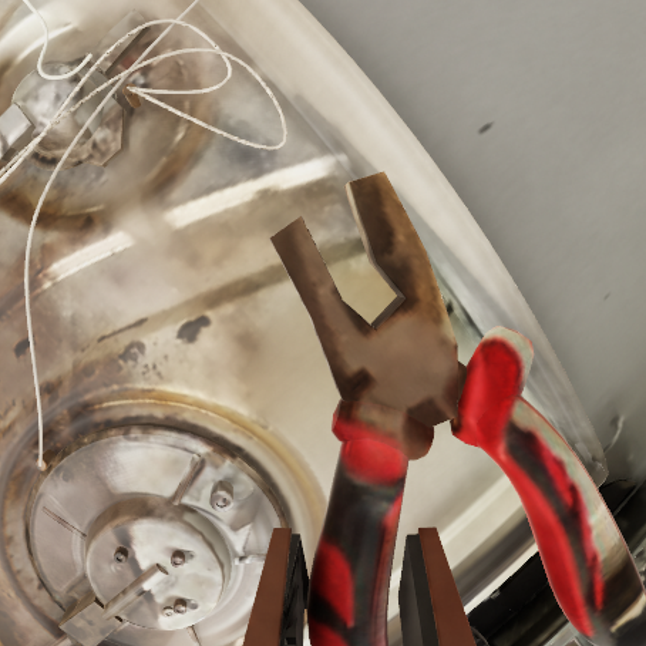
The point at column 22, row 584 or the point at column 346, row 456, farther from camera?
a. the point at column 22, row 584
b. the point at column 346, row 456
a
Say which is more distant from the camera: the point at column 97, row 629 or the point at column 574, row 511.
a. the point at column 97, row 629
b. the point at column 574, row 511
a
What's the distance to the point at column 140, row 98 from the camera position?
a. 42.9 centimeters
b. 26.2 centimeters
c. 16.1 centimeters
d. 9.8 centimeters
c
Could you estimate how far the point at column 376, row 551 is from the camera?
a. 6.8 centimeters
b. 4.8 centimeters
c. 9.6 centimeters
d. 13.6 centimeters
c
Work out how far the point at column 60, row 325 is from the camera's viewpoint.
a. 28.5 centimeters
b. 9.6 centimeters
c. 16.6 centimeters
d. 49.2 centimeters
c
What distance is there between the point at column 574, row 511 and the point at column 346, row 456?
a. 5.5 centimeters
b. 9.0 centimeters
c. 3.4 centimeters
a
